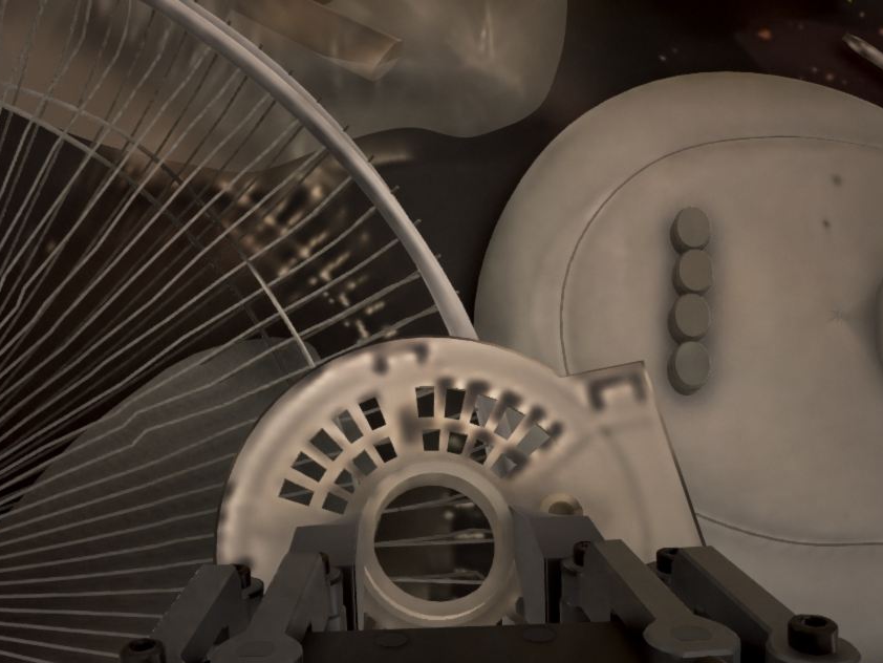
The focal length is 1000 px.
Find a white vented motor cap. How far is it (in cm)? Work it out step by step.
Position in the image: (595, 434)
Edges: (222, 488), (681, 472)
Size in the image = √((681 − 222)² + (488 − 472)²) = 459 px
True size ≈ 11.0 cm
Distance from the camera = focal length × true size / size in the image = 1000 × 11.0 / 459 = 24.0 cm
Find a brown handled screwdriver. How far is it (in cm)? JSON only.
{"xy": [880, 60], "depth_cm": 42.2}
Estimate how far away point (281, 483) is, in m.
0.241
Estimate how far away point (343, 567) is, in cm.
17.2
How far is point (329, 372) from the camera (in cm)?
24.9
